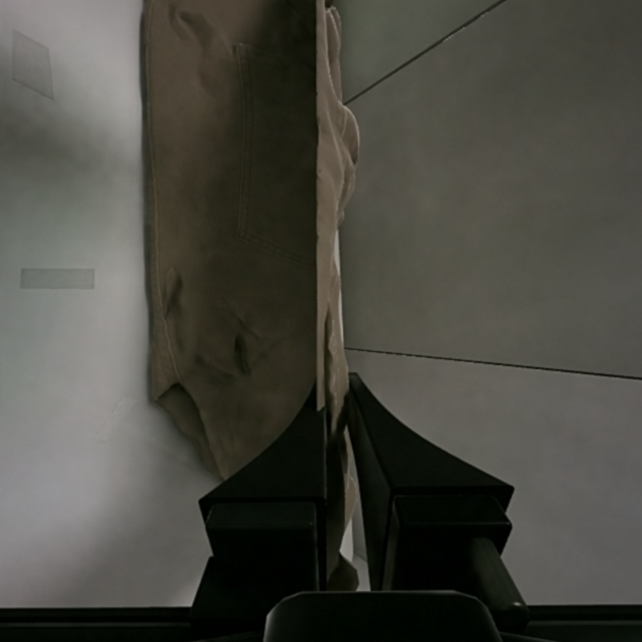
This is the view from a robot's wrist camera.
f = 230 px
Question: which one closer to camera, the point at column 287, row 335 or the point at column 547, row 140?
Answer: point at column 287, row 335

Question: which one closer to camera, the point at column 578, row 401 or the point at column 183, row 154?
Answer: point at column 183, row 154

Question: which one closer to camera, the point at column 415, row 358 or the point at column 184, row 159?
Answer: point at column 184, row 159

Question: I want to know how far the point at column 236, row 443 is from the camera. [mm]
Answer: 186

